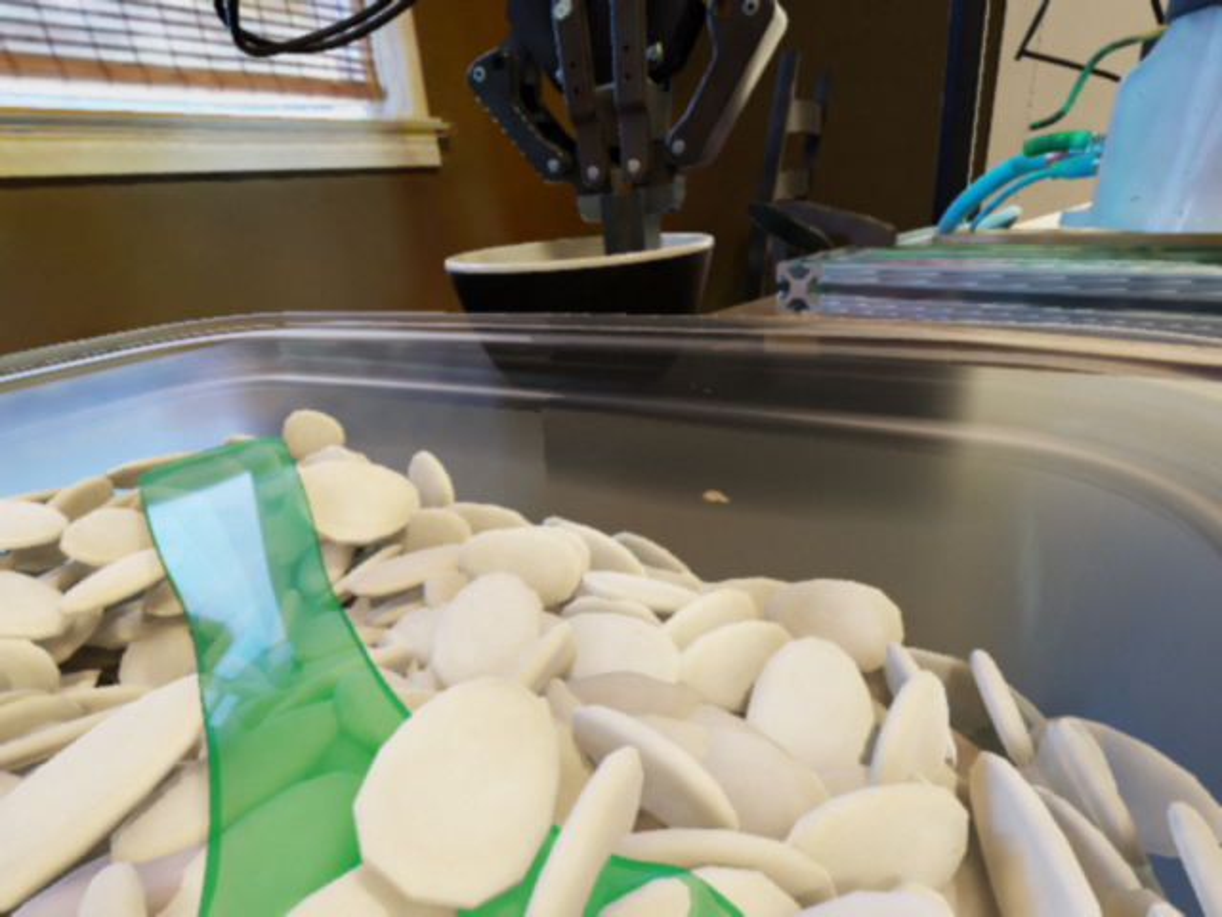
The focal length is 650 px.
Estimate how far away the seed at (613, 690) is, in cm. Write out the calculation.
Actual size ~ 1.4 cm
Endpoints: (567, 682), (696, 706)
Size in the image = sqrt((696 - 567)**2 + (706 - 682)**2) = 131 px
Distance from the camera = focal length * actual size / size in the image = 650 * 1.4 / 131 = 6.9 cm
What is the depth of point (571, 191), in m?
1.751
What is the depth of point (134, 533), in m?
0.097
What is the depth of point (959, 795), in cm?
5.7
